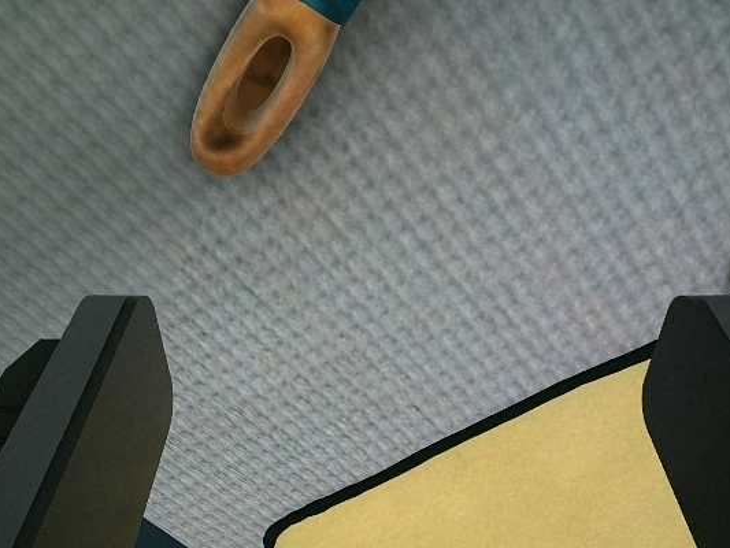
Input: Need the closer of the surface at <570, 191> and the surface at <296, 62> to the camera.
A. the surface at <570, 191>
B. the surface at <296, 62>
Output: B
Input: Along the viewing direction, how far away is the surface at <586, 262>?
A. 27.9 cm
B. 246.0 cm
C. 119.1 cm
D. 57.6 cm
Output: A
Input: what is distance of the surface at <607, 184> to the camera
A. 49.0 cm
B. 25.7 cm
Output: B
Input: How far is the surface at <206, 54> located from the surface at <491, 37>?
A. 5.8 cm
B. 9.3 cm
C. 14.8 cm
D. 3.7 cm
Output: B
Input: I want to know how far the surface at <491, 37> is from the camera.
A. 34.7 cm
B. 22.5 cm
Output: B
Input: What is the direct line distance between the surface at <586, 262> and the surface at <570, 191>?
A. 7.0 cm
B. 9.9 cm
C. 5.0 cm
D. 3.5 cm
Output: D
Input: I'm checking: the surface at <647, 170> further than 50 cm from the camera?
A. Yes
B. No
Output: B
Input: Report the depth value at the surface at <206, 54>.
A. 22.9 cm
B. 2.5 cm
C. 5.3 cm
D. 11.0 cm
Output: A
